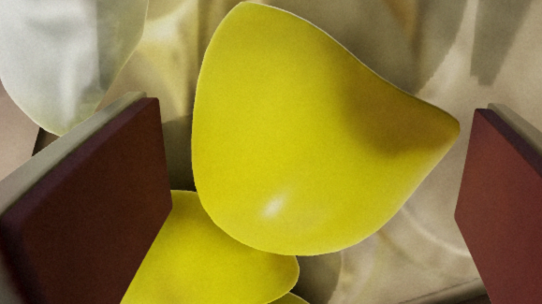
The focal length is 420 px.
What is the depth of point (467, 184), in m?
0.073
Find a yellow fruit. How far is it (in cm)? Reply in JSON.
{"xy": [269, 123], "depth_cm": 5.6}
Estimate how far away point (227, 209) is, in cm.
6.2
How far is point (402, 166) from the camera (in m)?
0.062
